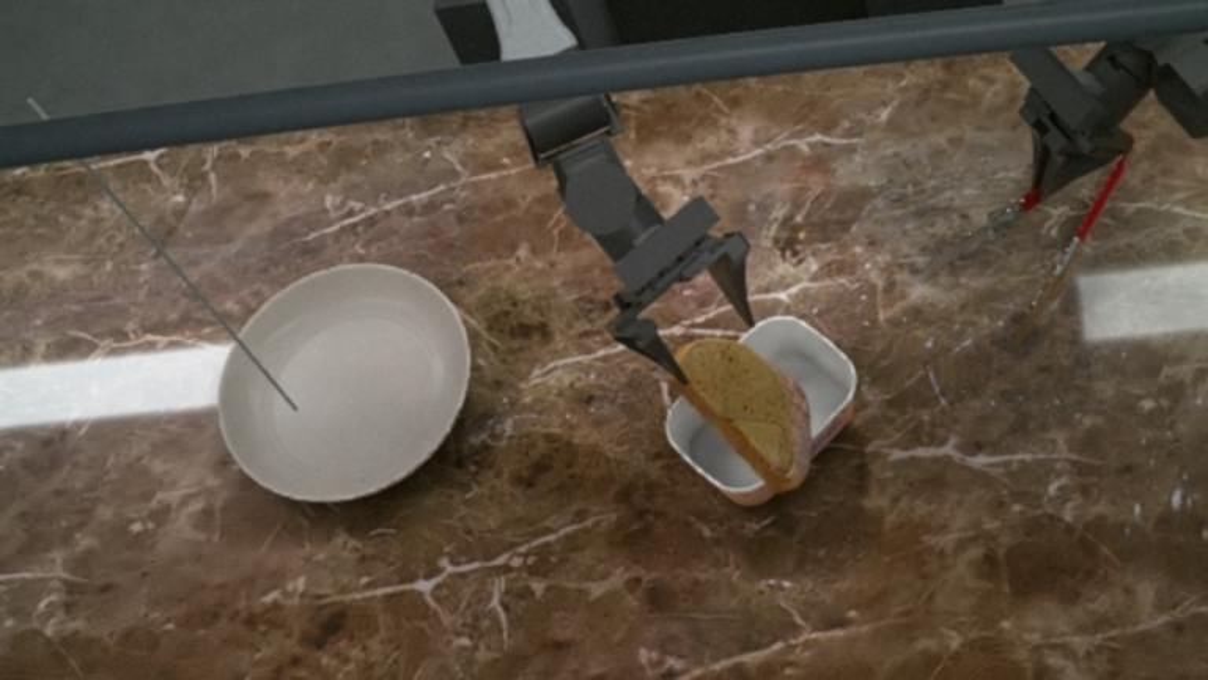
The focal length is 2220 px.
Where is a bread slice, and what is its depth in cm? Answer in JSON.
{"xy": [716, 386], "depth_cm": 195.0}
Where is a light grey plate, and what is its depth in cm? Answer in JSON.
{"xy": [367, 376], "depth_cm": 212.8}
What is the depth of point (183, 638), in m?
2.050
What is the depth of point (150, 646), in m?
2.055
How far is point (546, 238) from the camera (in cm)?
216.2
